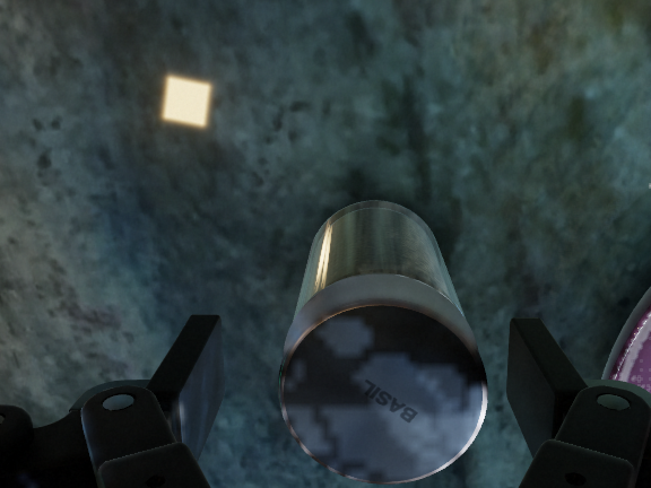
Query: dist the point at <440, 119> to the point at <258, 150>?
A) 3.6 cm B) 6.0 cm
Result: B
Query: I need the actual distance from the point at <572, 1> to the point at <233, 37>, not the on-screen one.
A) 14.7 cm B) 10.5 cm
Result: B
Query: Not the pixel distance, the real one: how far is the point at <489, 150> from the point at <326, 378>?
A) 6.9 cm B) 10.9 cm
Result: B
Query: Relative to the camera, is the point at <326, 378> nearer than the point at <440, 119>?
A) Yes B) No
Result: A
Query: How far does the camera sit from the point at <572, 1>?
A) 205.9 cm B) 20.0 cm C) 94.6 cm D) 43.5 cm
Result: B
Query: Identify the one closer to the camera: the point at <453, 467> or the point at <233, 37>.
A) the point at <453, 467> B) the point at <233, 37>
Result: B
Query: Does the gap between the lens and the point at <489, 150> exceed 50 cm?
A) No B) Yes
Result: A
